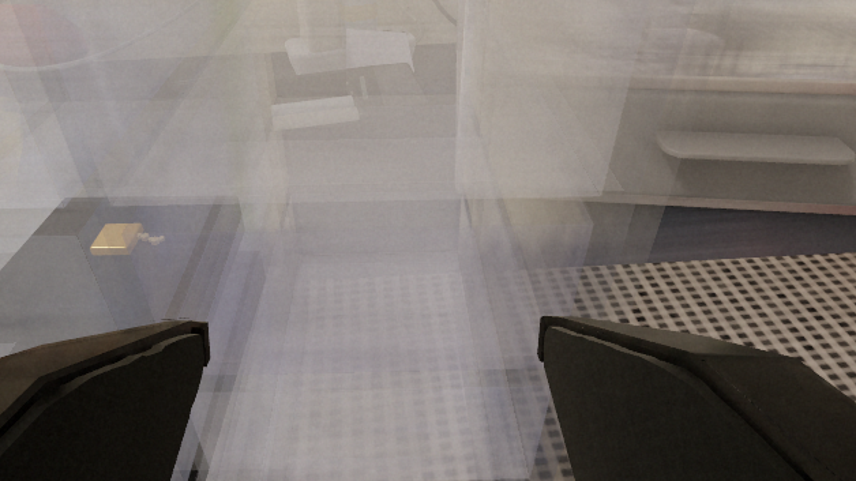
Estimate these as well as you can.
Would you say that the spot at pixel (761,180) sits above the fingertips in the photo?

yes

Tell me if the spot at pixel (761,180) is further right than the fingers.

yes

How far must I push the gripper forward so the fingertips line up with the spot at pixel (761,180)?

17.1 cm

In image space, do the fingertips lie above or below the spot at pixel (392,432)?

above

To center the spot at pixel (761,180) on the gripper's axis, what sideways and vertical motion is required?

right 16.7 cm; down 2.4 cm

